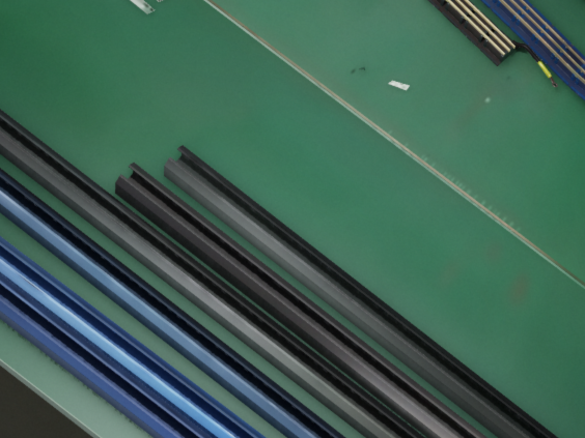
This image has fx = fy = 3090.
- sensor-to-black channel at (409, 348) distance: 445 cm
- distance from camera to the blue channel at (113, 387): 441 cm
- 3D distance between the black channel at (409, 348) and the surface at (416, 216): 23 cm
- the surface at (395, 204) z distance from camera: 459 cm
- camera-to-surface at (319, 337) distance: 445 cm
- estimated 3D distance, the surface at (191, 220) to the blue channel at (113, 387): 30 cm
- the surface at (224, 19) depth value: 467 cm
